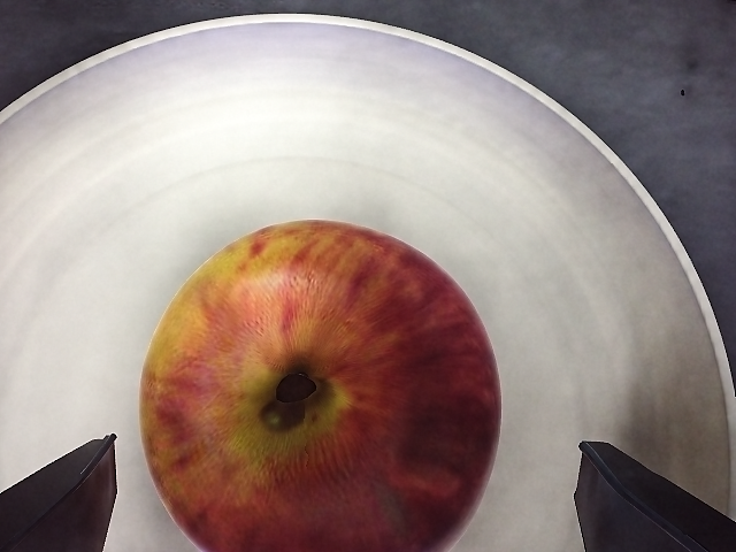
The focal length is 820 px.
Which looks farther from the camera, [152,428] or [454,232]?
[454,232]

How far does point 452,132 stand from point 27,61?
4.81 inches

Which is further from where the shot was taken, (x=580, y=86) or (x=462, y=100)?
(x=580, y=86)

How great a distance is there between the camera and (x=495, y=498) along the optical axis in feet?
0.641

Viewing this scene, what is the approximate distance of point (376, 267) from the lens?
142 mm

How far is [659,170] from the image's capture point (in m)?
0.232

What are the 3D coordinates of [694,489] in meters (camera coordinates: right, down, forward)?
(0.074, 0.048, 0.185)

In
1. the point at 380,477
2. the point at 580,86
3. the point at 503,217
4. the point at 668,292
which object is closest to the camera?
the point at 380,477

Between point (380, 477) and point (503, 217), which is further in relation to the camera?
point (503, 217)

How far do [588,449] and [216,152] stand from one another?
133 mm

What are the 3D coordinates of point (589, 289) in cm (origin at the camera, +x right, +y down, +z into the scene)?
(5.7, 0.3, 21.0)

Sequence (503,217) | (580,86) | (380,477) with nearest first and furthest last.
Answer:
(380,477)
(503,217)
(580,86)

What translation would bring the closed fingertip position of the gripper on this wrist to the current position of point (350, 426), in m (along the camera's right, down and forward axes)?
(0.000, -0.008, 0.001)

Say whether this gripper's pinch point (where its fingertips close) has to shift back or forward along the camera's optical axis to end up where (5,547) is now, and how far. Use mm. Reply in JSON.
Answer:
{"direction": "back", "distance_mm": 41}

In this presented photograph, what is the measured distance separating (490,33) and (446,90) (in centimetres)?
3.9

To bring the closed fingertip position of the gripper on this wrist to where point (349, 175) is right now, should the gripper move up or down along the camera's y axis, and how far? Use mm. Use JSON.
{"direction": "up", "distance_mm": 59}

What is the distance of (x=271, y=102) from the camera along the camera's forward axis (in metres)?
0.221

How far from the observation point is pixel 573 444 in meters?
0.200

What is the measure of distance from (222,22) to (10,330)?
9.3cm

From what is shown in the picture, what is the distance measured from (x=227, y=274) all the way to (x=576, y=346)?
0.340ft

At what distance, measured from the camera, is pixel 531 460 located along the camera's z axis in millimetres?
199

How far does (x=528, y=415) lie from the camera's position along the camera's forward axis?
0.202m

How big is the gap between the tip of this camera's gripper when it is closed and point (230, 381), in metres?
0.026

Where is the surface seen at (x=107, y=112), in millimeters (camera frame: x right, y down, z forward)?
(-67, -42, 210)

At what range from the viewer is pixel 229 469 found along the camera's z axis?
13.6 cm

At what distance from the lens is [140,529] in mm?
189

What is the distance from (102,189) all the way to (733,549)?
0.171 m
